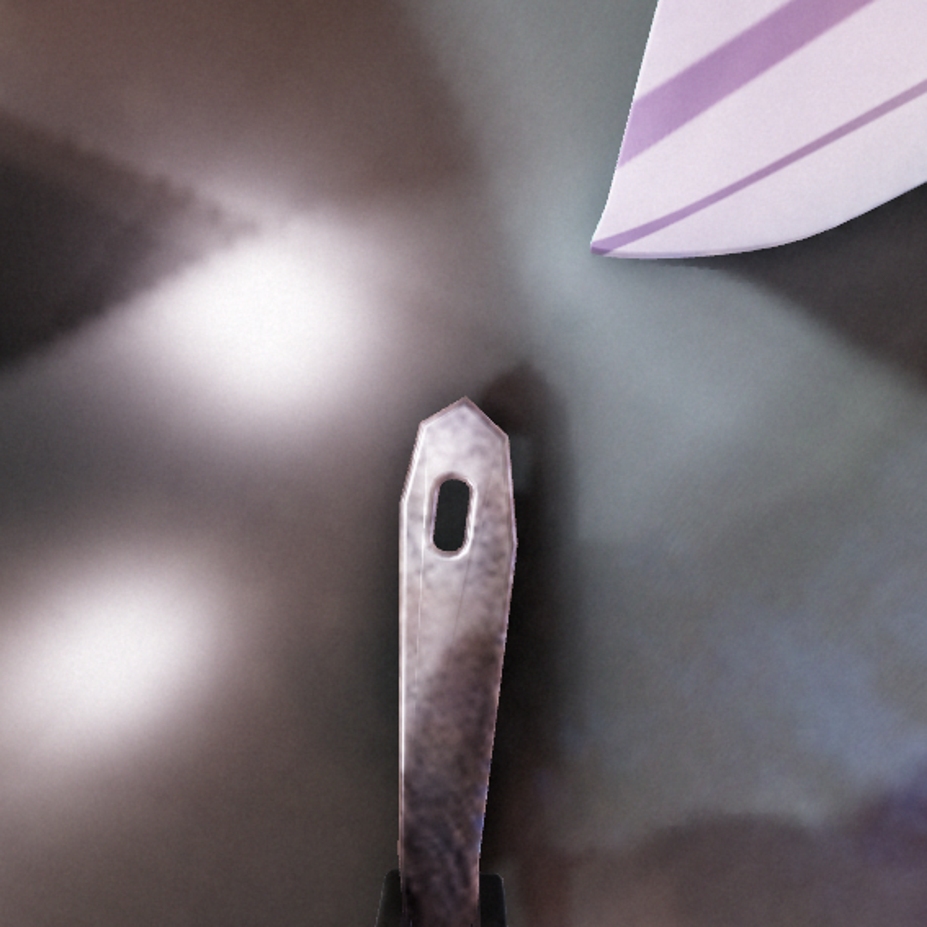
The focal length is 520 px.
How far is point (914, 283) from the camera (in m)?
0.095
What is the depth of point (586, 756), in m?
0.112
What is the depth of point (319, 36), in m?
0.089
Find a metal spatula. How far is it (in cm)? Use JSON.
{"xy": [468, 609], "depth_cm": 8.8}
